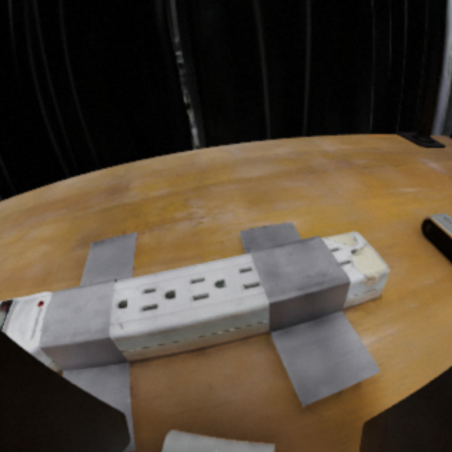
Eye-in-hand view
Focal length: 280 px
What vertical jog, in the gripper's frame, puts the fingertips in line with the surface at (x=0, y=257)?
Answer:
0.052 m up
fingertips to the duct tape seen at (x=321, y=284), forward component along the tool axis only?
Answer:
about 0.077 m
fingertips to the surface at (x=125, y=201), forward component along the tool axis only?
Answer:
about 0.215 m
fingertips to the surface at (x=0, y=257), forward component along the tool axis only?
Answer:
about 0.140 m
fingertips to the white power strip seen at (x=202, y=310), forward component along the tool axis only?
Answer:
about 0.067 m
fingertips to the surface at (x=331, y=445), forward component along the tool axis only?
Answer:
about 0.037 m
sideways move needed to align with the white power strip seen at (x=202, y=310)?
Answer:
0.025 m to the left
